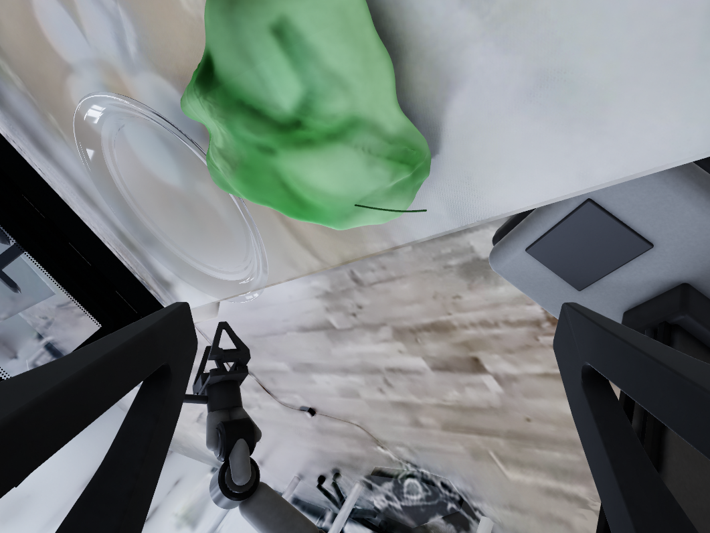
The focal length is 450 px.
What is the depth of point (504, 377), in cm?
165.6
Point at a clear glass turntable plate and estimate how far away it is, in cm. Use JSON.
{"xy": [190, 206], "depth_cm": 43.6}
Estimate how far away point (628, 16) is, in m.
0.174
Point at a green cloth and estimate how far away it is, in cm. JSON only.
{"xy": [288, 60], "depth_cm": 20.1}
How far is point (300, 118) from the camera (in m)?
0.217
